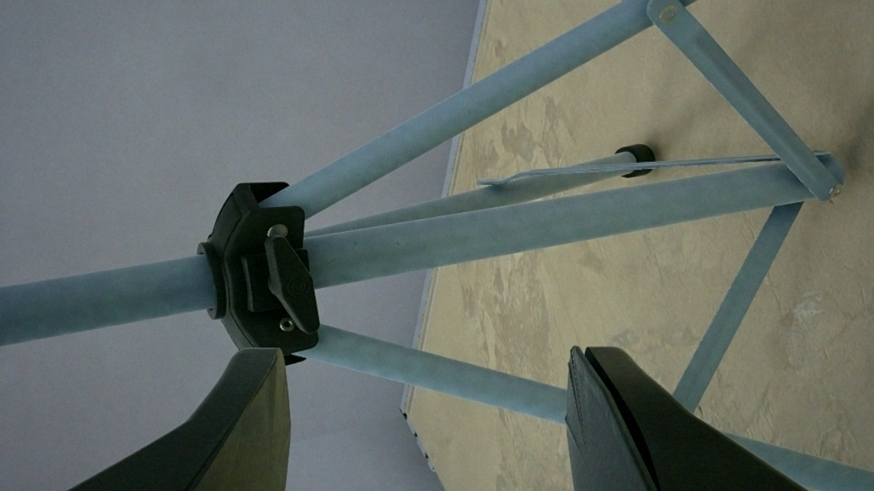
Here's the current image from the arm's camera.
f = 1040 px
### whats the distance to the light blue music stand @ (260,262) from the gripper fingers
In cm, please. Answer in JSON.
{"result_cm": 21.5}

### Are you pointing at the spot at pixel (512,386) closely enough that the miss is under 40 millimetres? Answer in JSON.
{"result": false}

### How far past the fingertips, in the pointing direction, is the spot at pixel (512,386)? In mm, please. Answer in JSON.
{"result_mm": 224}

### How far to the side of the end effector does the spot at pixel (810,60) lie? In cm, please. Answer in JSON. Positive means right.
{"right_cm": 17.7}

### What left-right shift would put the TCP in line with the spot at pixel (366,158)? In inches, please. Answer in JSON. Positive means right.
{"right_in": -0.9}

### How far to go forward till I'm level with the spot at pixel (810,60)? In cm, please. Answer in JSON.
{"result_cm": 37.0}

